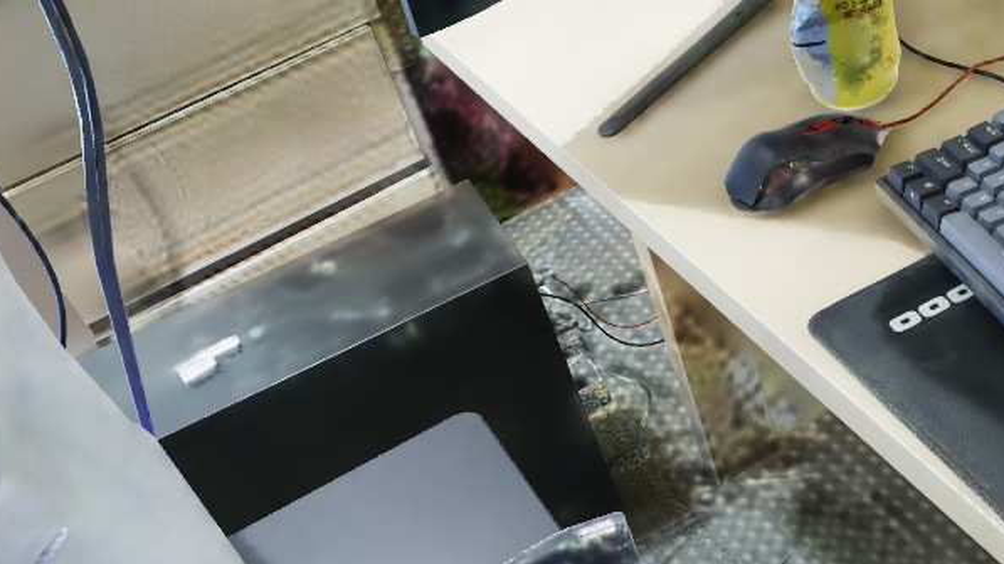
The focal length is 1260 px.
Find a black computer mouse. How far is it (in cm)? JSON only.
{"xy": [819, 148], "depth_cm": 85.9}
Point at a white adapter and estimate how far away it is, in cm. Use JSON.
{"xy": [195, 374], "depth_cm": 146.3}
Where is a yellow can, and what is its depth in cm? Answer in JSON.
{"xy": [841, 68], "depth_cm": 91.1}
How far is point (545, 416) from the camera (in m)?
1.607
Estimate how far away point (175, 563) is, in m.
0.382
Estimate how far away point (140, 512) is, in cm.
36.3
